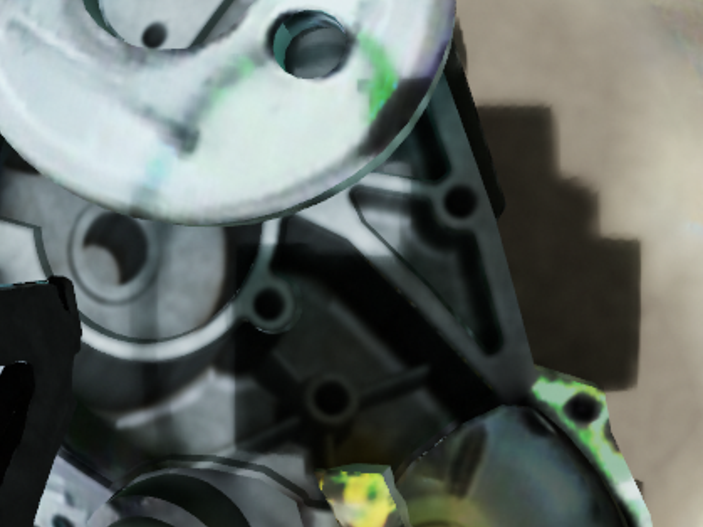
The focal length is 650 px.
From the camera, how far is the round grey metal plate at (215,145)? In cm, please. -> 19.5 cm
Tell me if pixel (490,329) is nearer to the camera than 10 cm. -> No
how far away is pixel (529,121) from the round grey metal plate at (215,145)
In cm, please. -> 16.9 cm
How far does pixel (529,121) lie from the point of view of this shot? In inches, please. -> 11.8 in
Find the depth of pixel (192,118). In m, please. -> 0.196 m
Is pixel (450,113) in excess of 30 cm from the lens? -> No
